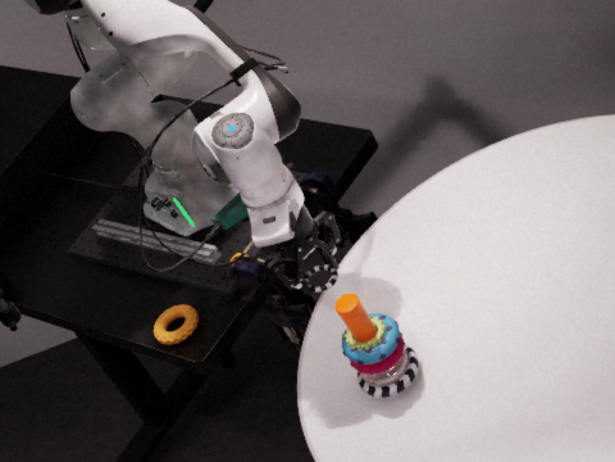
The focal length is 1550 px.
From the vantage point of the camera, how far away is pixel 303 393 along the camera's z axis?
8.568ft

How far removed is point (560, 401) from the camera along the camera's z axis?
7.798 ft

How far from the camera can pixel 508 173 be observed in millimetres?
2780

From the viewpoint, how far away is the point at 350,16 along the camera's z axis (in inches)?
158.72

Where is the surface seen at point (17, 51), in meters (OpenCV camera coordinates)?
(-0.748, -0.461, 4.007)

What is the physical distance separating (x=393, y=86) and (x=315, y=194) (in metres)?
1.327

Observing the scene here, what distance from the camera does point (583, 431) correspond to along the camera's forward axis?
2319mm

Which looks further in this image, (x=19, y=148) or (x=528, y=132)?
(x=19, y=148)

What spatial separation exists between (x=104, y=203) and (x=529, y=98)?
4.858ft

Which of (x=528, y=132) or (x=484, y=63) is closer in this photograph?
(x=528, y=132)

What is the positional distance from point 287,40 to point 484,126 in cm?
63.5

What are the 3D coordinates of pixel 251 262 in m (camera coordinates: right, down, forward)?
(-0.102, 0.057, 2.834)

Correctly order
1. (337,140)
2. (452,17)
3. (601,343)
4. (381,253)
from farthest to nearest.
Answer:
1. (452,17)
2. (337,140)
3. (381,253)
4. (601,343)

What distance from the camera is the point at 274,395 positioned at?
418.2cm

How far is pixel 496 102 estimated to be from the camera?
4260 millimetres

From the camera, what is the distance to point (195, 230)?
297.2cm

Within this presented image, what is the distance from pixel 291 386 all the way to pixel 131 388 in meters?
0.441
